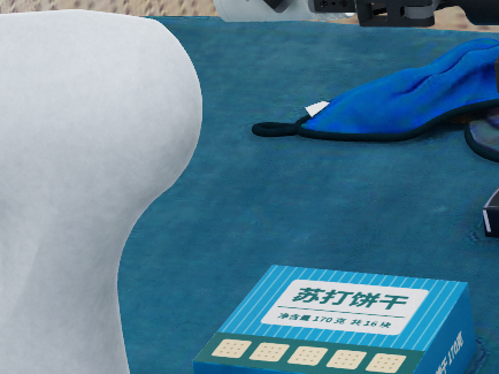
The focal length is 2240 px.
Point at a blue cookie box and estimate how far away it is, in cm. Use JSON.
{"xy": [383, 346], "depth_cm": 153.6}
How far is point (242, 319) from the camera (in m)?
1.594
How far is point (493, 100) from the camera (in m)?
1.936
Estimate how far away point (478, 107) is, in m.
1.936
